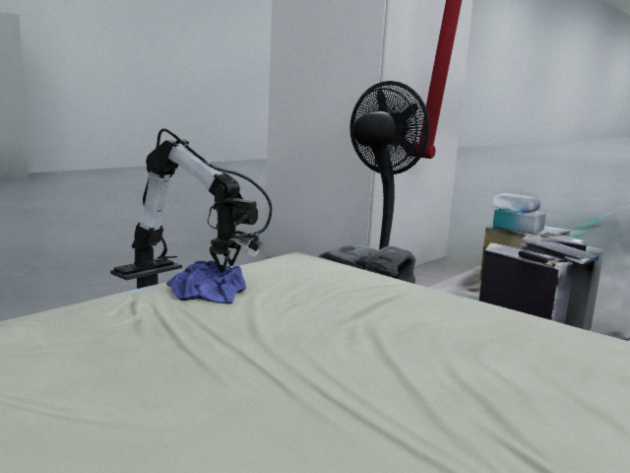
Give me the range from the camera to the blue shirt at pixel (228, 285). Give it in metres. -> 1.83 m
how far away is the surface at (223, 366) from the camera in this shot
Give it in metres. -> 1.35 m
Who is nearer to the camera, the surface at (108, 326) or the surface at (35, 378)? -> the surface at (35, 378)
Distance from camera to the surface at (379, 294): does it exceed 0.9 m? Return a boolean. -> true
